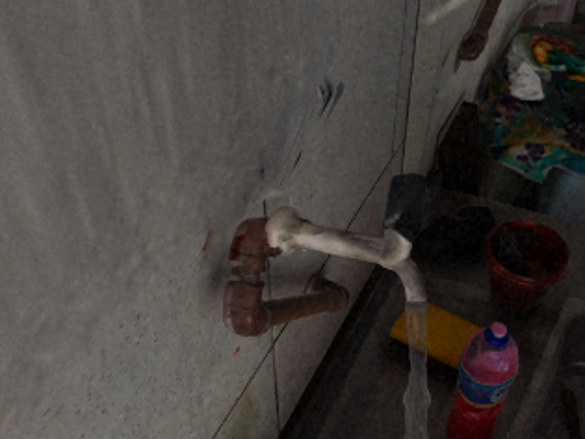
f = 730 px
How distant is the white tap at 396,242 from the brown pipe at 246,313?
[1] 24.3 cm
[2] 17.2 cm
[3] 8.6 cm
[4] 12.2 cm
[4]

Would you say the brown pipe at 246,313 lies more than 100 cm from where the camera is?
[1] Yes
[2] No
[2]

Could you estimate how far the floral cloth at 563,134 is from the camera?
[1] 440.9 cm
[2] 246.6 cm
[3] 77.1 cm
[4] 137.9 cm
[4]

